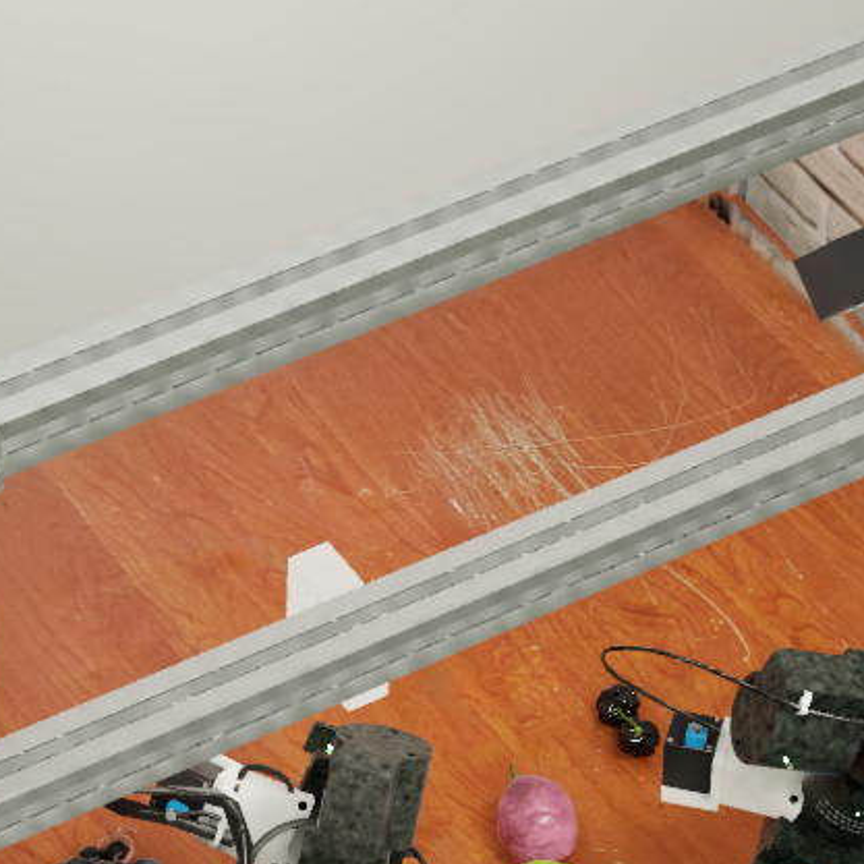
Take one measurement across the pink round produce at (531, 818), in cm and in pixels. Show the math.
Physical size ≈ 5.5 cm
Endpoints: (497, 808), (578, 832)
Size in the image = sqrt((578 - 497)^2 + (832 - 808)^2) = 84 px
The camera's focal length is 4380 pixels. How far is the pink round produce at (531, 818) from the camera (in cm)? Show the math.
Depth = focal length * physical size / size in the image = 4380 * 5.5 / 84 = 286.8 cm
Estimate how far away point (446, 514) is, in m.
3.187
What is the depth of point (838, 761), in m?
2.603
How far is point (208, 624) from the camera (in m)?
3.121
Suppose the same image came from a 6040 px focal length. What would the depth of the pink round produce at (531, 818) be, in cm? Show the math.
Depth = focal length * physical size / size in the image = 6040 * 5.5 / 84 = 395.5 cm
